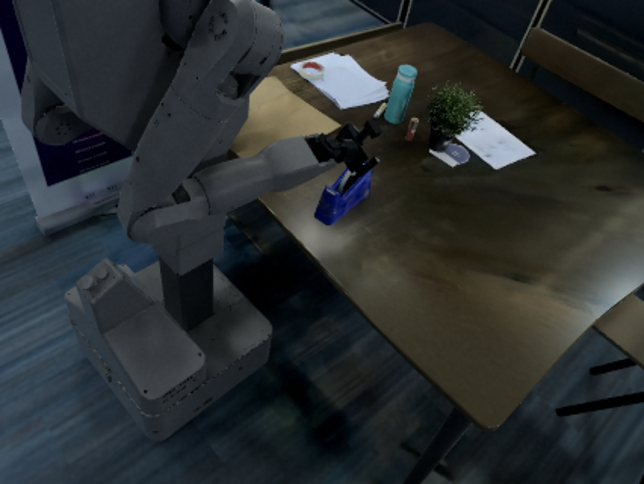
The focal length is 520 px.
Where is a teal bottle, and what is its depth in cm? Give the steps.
Position in the image: (407, 85)
Edge pixels: (392, 123), (405, 78)
Apparent size = sqrt((405 - 392)^2 + (123 - 78)^2) = 47 px
Real size: about 16.7 cm
Distance = focal length * real size / apparent size = 520 * 16.7 / 47 = 184.8 cm
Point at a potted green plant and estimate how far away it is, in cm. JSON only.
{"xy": [446, 118], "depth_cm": 164.6}
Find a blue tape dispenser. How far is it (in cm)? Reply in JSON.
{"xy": [324, 212], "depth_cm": 145.3}
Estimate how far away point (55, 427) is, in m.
1.695
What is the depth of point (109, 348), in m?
1.433
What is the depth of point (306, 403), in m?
1.896
